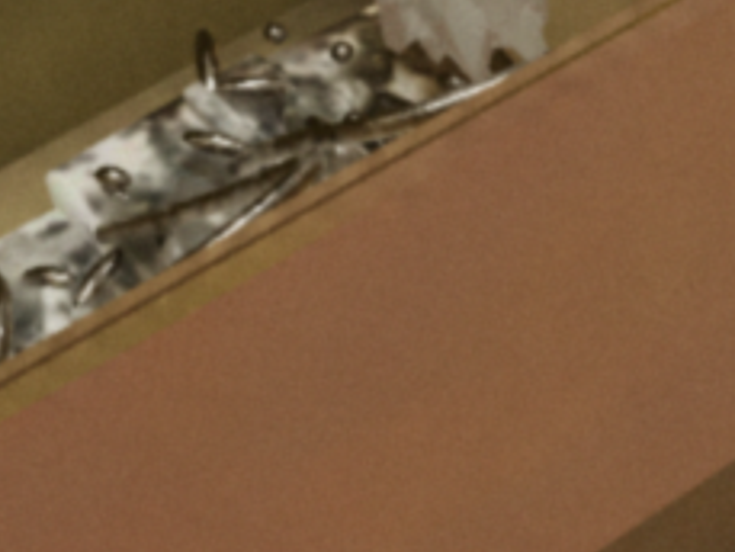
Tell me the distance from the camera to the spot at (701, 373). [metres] 0.155m.
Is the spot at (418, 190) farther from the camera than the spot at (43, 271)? No.
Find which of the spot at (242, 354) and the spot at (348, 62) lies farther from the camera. The spot at (348, 62).
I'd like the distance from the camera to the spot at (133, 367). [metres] 0.115m.
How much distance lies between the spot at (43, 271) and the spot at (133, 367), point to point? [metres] 0.134m.
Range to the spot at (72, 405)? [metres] 0.114m.
